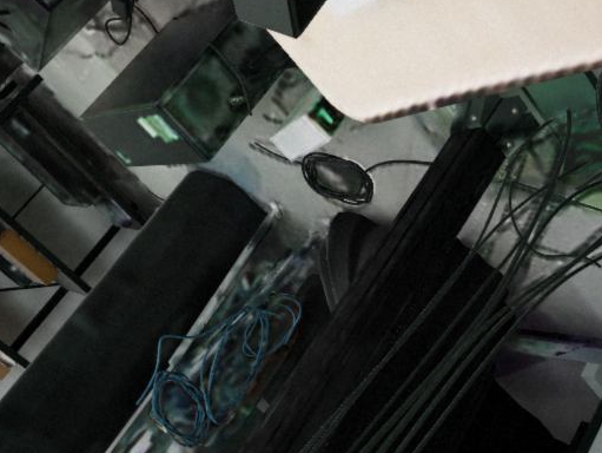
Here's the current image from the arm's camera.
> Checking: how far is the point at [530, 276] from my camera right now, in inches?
73.6 in
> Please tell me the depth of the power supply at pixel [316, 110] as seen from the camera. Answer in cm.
160.1 cm
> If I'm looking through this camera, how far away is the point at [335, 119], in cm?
161.8 cm
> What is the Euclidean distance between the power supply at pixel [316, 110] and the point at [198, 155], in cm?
26.8 cm
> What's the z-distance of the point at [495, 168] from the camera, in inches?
53.9 in
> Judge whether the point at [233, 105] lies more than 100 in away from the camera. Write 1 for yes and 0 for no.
0
